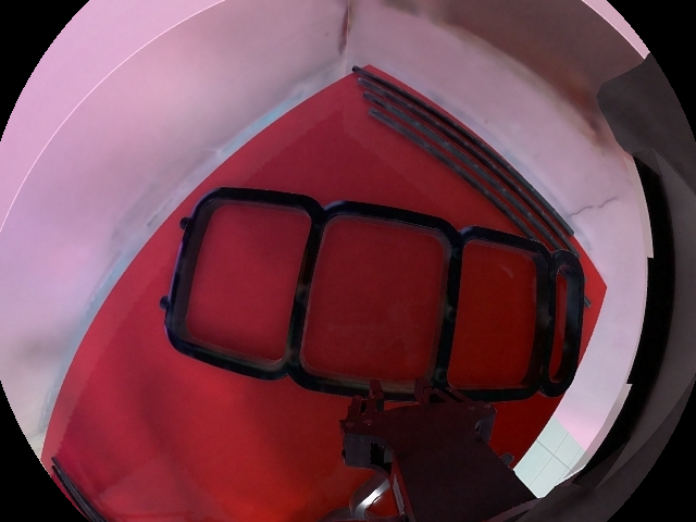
depth diff the spot at pixel (413,225) - the spot at pixel (370,396) ... 8.7 centimeters
depth diff the spot at pixel (340,215) - the spot at pixel (450,415) ... 13.2 centimeters
sensor-to-spot at pixel (193,252) distance ... 23.7 centimeters
camera-to-spot at pixel (524,389) distance ... 20.5 centimeters
the spot at pixel (465,241) depth value ... 23.7 centimeters
